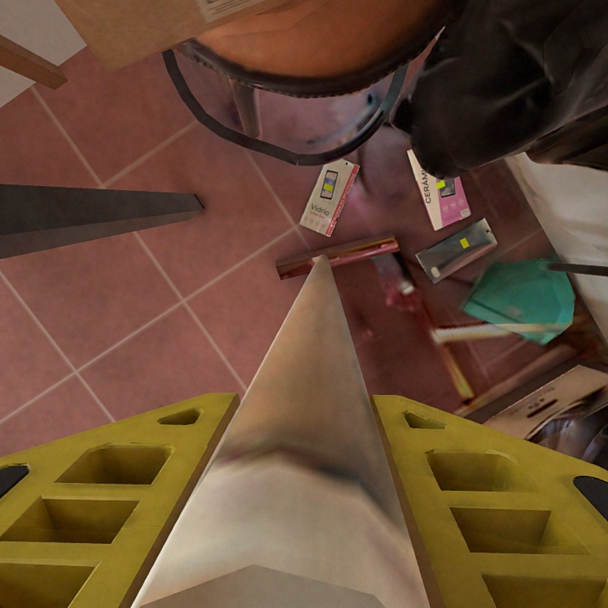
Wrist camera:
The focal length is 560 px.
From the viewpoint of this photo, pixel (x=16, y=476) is 2.6 in away.
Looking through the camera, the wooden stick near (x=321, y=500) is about 1.7 in away.
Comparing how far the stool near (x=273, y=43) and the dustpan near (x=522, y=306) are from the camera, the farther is the dustpan.
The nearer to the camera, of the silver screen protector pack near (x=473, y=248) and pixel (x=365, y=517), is pixel (x=365, y=517).
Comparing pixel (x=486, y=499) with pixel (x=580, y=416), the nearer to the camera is pixel (x=486, y=499).
